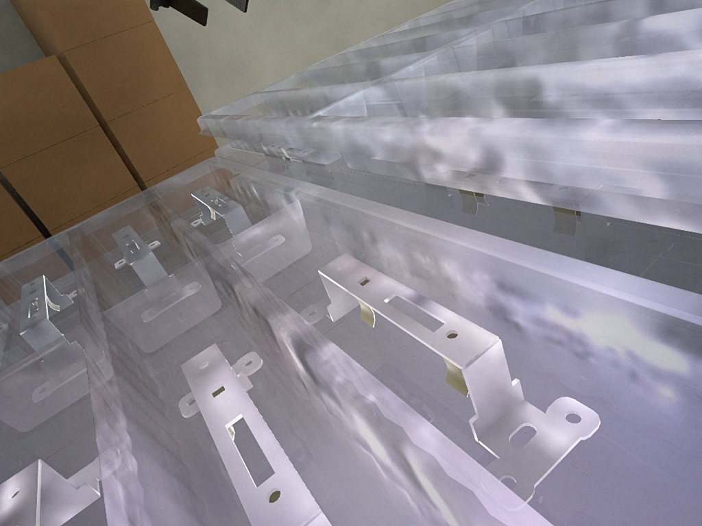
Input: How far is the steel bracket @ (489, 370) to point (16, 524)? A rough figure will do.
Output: approx. 4 inches
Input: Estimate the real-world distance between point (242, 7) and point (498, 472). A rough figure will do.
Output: approx. 28 inches
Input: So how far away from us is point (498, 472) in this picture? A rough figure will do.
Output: approx. 4 inches
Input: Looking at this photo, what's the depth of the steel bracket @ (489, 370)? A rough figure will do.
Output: approx. 4 inches
